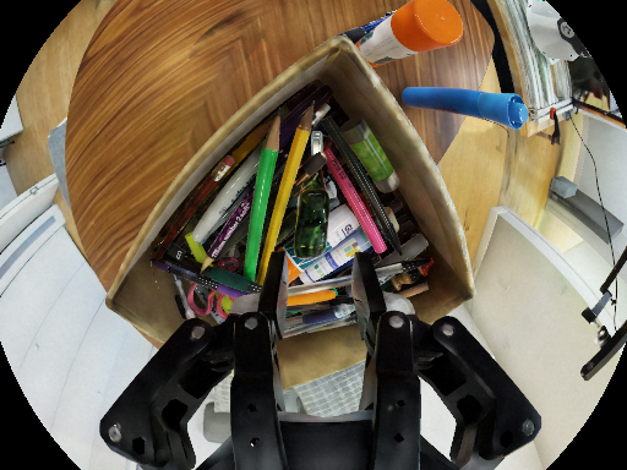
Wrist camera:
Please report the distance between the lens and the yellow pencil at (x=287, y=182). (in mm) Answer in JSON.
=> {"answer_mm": 125}
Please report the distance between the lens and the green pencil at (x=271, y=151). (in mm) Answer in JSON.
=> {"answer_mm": 114}
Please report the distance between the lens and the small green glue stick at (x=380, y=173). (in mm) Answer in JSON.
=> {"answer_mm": 150}
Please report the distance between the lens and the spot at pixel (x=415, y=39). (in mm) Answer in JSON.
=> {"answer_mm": 69}
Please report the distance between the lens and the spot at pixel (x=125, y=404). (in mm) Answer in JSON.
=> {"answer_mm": 37}
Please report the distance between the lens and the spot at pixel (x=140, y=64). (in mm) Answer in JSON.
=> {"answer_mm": 119}
